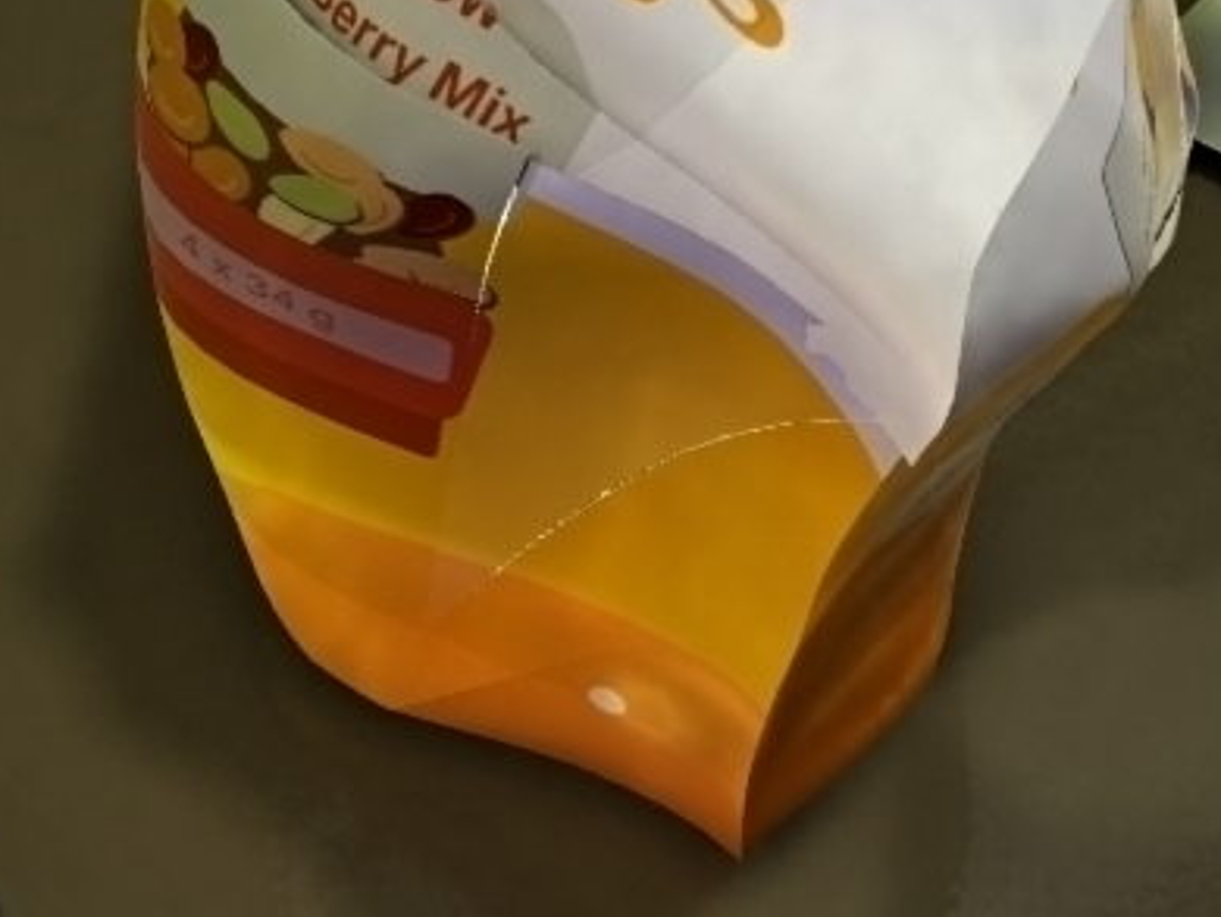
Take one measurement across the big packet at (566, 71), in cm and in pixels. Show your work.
True size: about 13.0 cm
Endpoints: (138, 35), (1195, 124)
Size in the image = sqrt((1195 - 138)^2 + (124 - 35)^2) = 1061 px
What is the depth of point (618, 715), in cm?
30.1
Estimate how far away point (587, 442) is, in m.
0.267
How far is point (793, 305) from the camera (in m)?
0.220
